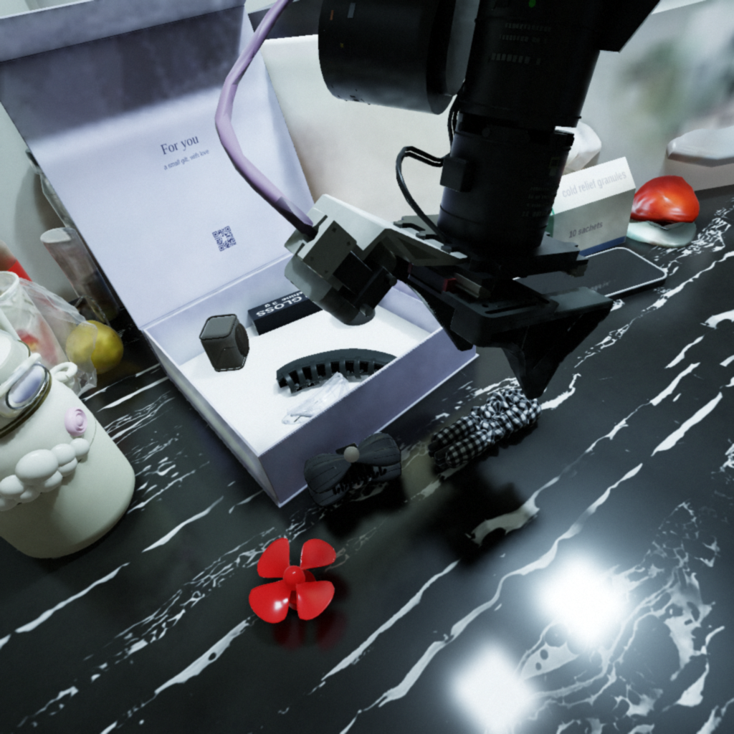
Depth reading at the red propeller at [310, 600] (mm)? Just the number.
282

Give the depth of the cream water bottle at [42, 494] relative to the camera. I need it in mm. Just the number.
312

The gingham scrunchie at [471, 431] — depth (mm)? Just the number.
371

